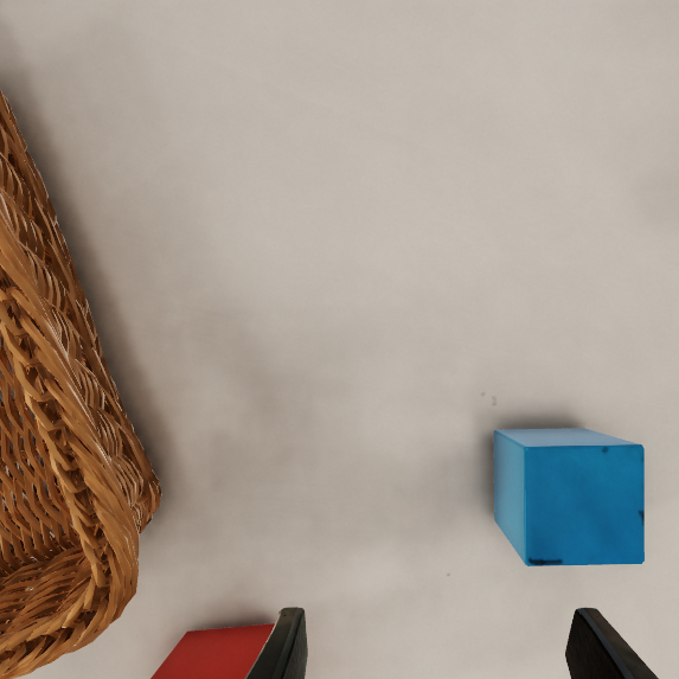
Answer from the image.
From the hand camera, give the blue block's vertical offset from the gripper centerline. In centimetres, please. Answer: 0.2 up
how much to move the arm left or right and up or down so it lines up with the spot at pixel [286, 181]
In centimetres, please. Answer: 7.0 to the left; 13.1 up
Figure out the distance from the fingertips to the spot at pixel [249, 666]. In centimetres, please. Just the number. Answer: 12.0
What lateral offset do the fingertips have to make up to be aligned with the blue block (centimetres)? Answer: 6.6 to the right
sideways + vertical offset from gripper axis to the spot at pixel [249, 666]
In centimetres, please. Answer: 8.0 to the left; 8.0 down
